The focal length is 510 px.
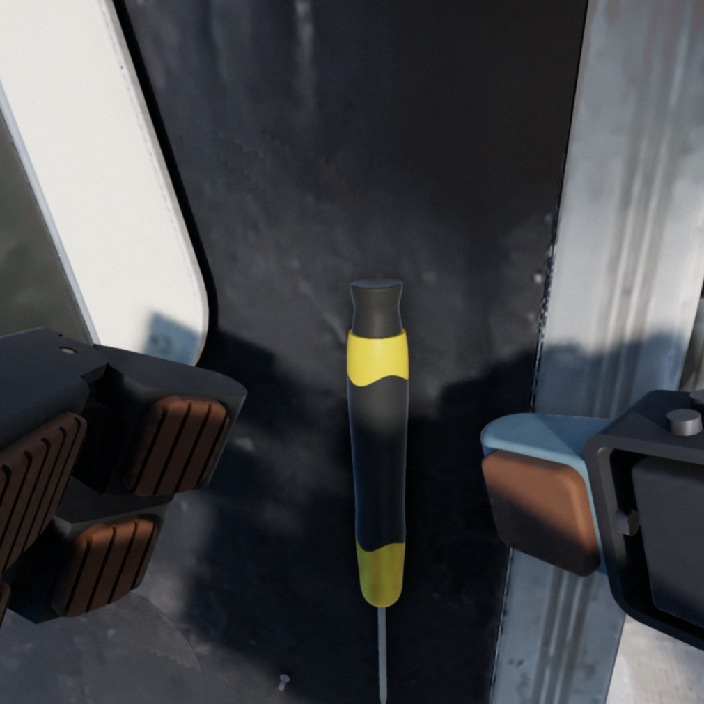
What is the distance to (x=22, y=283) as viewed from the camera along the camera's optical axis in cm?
14.2

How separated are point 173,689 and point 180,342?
0.15 m

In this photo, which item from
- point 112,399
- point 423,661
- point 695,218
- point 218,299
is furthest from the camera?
point 423,661

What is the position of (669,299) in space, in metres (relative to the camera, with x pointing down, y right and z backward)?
(-0.012, 0.075, -0.121)

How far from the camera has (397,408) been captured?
130 mm

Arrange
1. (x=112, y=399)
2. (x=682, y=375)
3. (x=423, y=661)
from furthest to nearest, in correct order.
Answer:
1. (x=682, y=375)
2. (x=423, y=661)
3. (x=112, y=399)

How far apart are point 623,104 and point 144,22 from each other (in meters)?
0.11

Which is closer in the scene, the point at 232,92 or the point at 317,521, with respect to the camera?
the point at 232,92

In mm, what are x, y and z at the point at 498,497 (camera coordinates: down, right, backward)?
(25, 26, -89)

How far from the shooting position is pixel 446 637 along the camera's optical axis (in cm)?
16.4

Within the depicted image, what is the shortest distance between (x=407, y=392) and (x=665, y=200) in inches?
2.89

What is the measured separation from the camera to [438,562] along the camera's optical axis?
0.513ft

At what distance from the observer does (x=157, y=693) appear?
199 mm

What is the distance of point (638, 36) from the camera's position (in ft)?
0.35

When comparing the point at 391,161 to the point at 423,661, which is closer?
the point at 391,161

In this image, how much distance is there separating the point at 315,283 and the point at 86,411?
73 millimetres

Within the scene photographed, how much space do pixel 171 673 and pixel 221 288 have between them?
0.499 ft

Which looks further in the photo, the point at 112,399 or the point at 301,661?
the point at 301,661

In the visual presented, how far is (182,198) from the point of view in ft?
0.45

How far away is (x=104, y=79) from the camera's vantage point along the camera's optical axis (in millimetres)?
117

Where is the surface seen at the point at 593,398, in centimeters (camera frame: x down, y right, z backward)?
(1.2, 6.2, -13.1)

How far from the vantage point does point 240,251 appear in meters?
0.14

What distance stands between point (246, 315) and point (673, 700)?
0.70 meters
